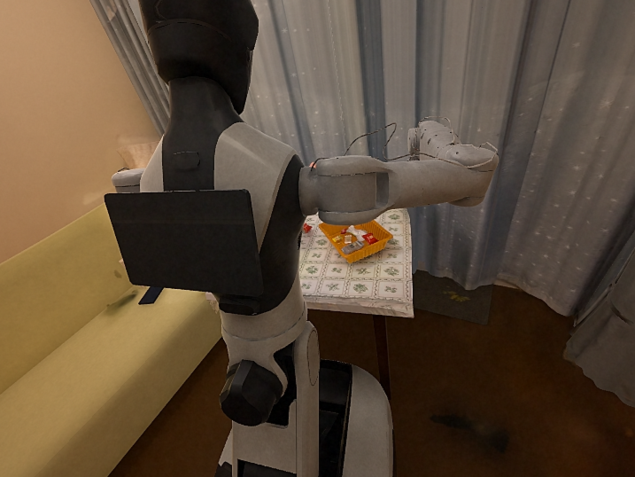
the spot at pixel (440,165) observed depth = 56 cm.
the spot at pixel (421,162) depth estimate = 56 cm.
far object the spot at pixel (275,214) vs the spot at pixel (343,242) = The spot at pixel (343,242).
